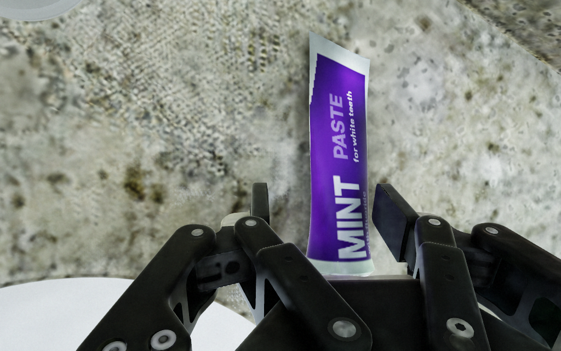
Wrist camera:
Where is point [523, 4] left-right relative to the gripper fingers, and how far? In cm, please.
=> Right by 12.2 cm
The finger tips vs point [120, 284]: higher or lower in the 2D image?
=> Higher
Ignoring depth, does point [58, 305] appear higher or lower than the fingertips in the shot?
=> Lower
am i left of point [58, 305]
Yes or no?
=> No
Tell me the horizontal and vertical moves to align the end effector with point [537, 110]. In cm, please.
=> Right by 15.8 cm / up by 3.0 cm
